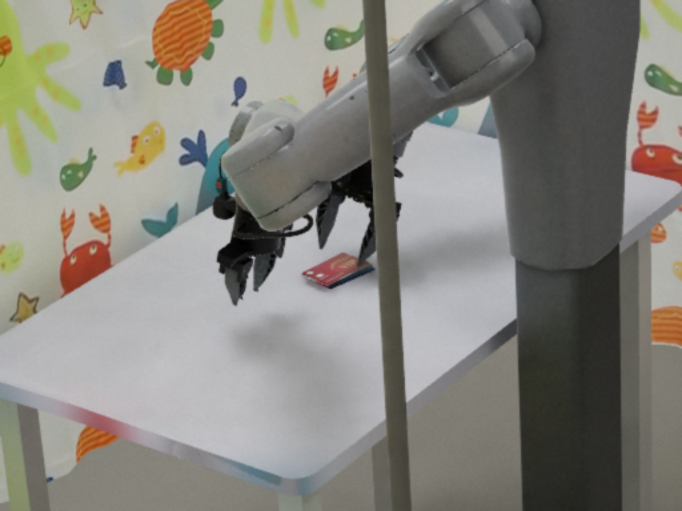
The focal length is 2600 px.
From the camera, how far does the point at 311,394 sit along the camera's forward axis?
3.390 metres

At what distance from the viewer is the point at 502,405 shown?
483.0 cm

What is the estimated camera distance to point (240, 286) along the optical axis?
138.76 inches

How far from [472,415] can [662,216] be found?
1039mm

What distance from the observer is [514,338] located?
16.610ft

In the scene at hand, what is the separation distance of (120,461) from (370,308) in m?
1.245

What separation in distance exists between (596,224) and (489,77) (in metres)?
0.353

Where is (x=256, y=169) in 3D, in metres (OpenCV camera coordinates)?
(-0.100, -0.102, 3.073)

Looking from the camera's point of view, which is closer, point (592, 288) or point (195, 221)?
point (592, 288)

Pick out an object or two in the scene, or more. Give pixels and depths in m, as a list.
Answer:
- red card (333,266): 3.695 m

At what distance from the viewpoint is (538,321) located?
342.7 centimetres

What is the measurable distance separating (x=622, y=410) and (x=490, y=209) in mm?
417

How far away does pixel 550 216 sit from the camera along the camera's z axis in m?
3.320

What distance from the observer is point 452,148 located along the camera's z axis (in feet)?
13.371

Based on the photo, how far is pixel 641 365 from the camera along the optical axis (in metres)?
3.993

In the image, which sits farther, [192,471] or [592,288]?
[192,471]

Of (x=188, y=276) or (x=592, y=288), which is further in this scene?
(x=188, y=276)

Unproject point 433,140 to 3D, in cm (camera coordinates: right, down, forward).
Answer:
(14.6, -18.2, 410.8)
